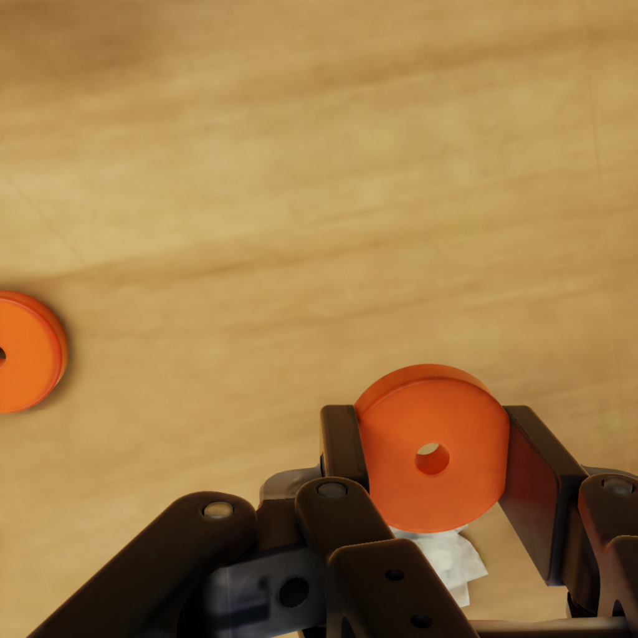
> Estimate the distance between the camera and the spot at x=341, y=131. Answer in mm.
The depth at the spot at x=341, y=131 is 226 mm.
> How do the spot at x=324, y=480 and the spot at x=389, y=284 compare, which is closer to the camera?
Measured from the camera, the closer of the spot at x=324, y=480 and the spot at x=389, y=284 is the spot at x=324, y=480.
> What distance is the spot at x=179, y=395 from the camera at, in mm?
In this image, the depth of the spot at x=179, y=395 is roughly 243 mm.
